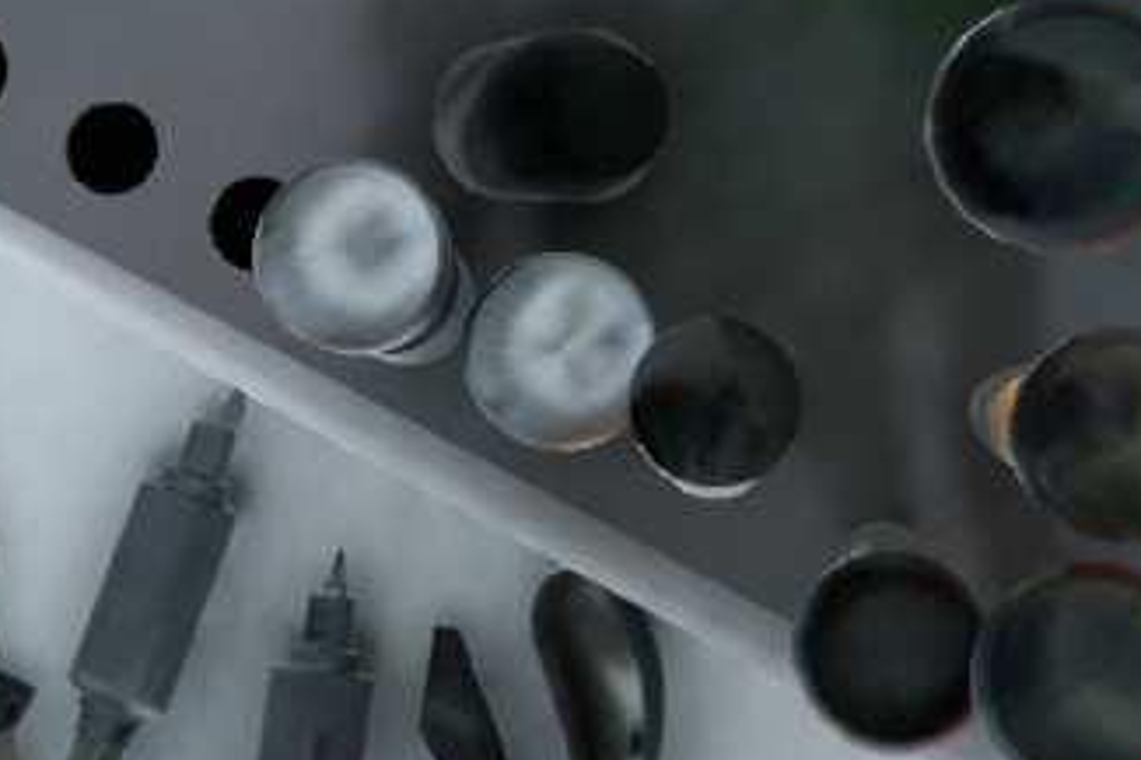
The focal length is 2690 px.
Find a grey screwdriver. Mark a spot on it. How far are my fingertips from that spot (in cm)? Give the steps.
Where the fingertips would meet: at (282, 427), depth ~ 11.0 cm
Grey screwdriver: at (173, 509), depth ~ 38.5 cm
Forward = object depth - fingertip depth = 38.5 - 11.0 = 27.5 cm
Right of the fingertips ~ -2.2 cm
Down from the fingertips ~ 3.5 cm
Total distance = sqrt(forward**2 + right**2 + down**2) = sqrt(27.5**2 + (-2.2)**2 + 3.5**2) = 27.8 cm
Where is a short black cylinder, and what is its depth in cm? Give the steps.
Position in the image: (565, 89)
Edge pixels: (551, 32), (551, 199)
Apparent size = 199 - 32 = 167 px
Real size ~ 1.8 cm
Distance = focal length * real size / apparent size = 2690 * 1.8 / 167 = 29.0 cm
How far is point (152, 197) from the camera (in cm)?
31.6
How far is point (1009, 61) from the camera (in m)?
0.223
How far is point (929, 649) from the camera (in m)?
0.224
